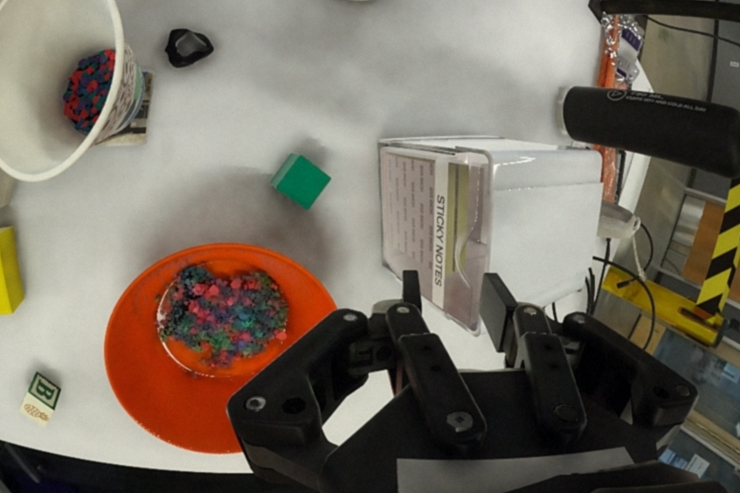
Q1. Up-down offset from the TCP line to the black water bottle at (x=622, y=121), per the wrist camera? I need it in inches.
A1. up 4.2 inches

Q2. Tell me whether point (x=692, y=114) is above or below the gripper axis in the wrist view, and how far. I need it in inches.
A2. up 4.9 inches

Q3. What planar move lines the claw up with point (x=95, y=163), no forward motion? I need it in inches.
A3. left 9.2 inches and up 3.0 inches

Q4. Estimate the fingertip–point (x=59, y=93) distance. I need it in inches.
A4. approximately 10.7 inches

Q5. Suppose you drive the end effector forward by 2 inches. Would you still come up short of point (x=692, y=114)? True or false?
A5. true

